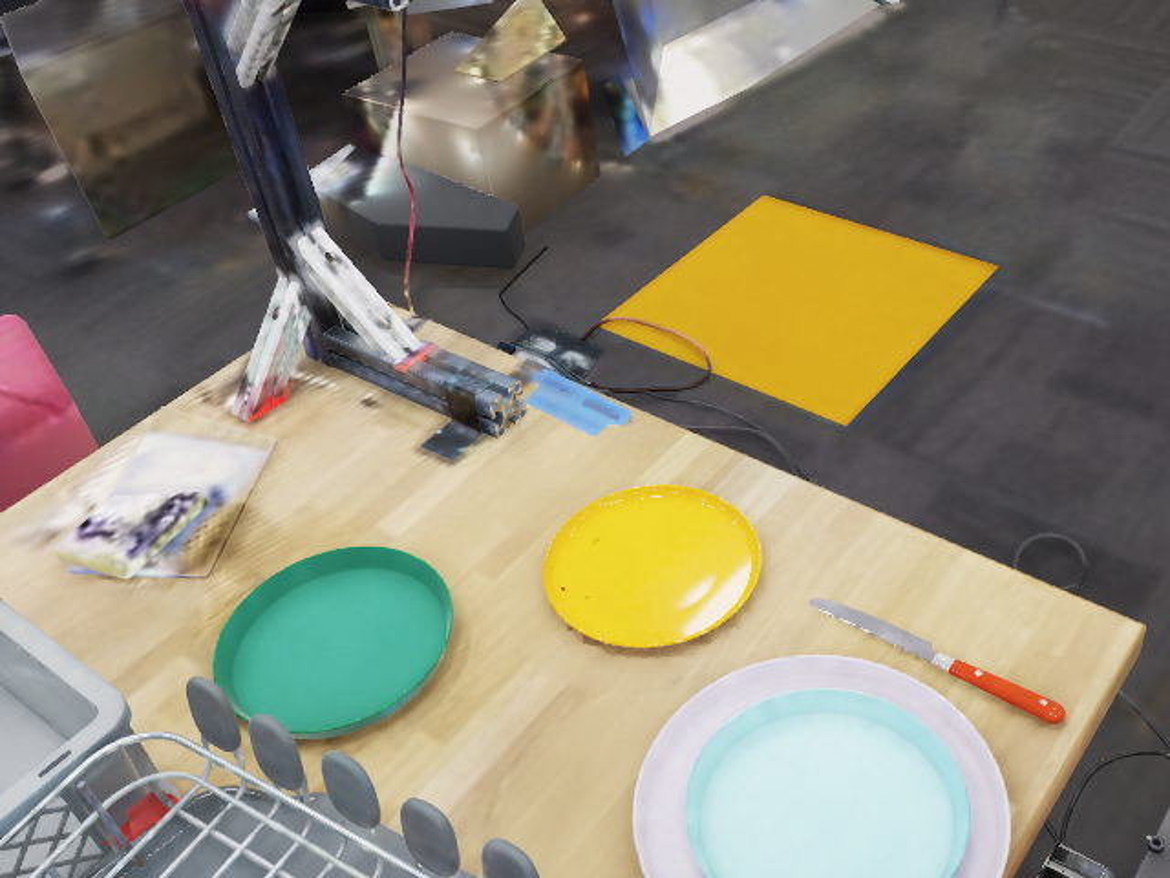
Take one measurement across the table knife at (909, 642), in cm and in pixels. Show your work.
Actual size: about 20.5 cm
Opposite edges: (818, 598), (1065, 718)
Size in the image = sqrt((1065 - 818)^2 + (718 - 598)^2) = 275 px
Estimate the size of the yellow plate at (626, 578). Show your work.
Actual size: about 17.7 cm
Opposite edges: (543, 566), (760, 566)
Size in the image = 760 - 543 = 217 px
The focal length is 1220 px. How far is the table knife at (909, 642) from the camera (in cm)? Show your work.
Depth = focal length * actual size / size in the image = 1220 * 20.5 / 275 = 90.9 cm
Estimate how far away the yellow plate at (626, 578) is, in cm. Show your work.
Depth = focal length * actual size / size in the image = 1220 * 17.7 / 217 = 99.5 cm
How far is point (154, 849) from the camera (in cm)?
80.9
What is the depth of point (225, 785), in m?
0.834
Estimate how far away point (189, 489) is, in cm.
110.7
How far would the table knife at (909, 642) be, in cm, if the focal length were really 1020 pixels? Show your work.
Depth = focal length * actual size / size in the image = 1020 * 20.5 / 275 = 76.0 cm
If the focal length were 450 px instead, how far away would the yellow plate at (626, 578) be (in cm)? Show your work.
Depth = focal length * actual size / size in the image = 450 * 17.7 / 217 = 36.7 cm
